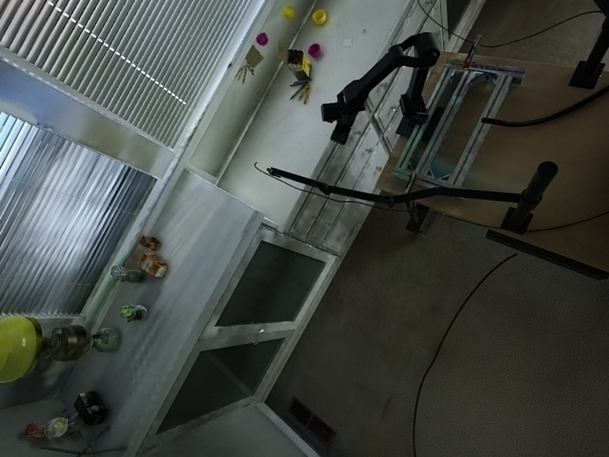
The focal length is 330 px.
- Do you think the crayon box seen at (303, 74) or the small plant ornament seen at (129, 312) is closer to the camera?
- The small plant ornament
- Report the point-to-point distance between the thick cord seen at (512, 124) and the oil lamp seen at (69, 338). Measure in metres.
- Approx. 1.7 m
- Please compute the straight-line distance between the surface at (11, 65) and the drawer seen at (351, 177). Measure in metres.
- Approx. 1.3 m
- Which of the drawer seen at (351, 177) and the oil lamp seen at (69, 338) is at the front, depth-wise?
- The oil lamp
